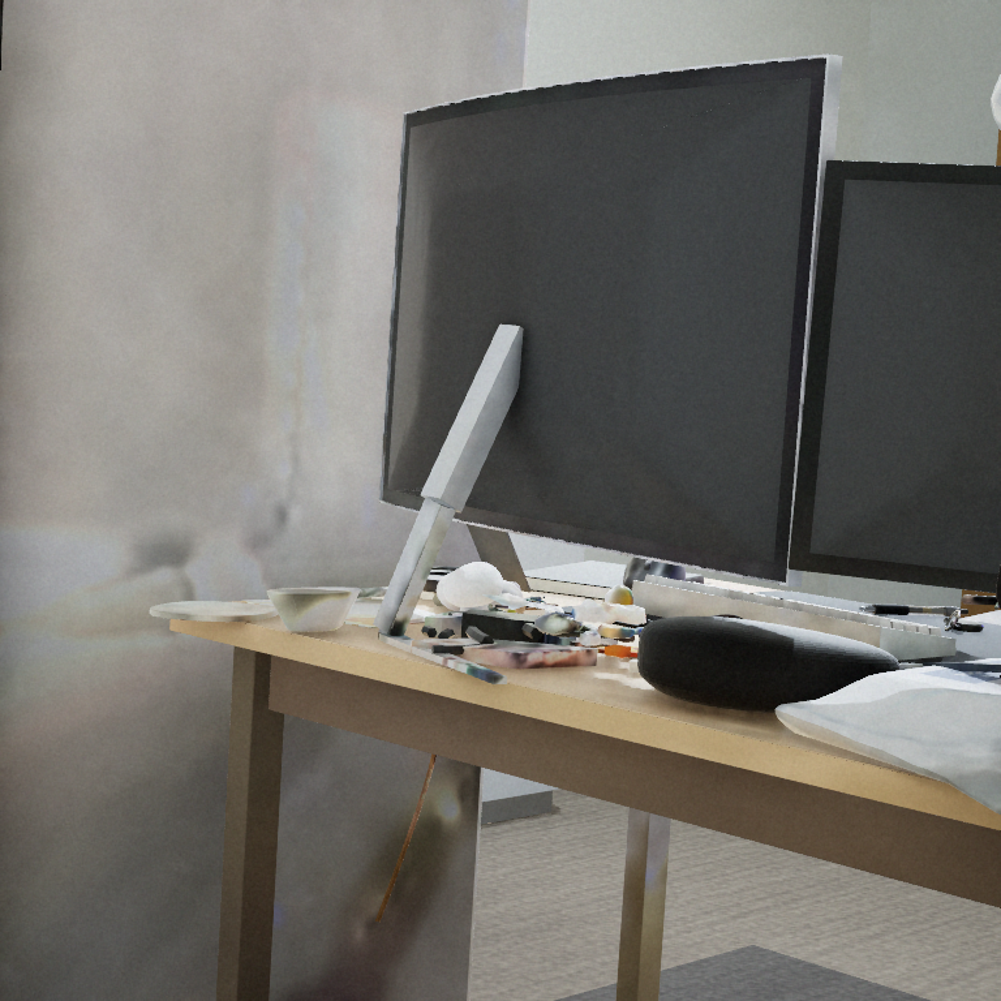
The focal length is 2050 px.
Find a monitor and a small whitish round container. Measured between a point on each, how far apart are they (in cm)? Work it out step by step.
Monitor: at (624, 421), depth ≈ 171.7 cm
Small whitish round container: at (301, 605), depth ≈ 183.0 cm
Gap across the image ≈ 32.3 cm
Depth gap = 183.0 - 171.7 = 11.3 cm
Straight-line distance = √(gap across the image² + depth gap²) = √(32.3² + 11.3²) = 34.2 cm
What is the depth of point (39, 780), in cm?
204.0
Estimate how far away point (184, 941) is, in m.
2.191
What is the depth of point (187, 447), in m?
2.128
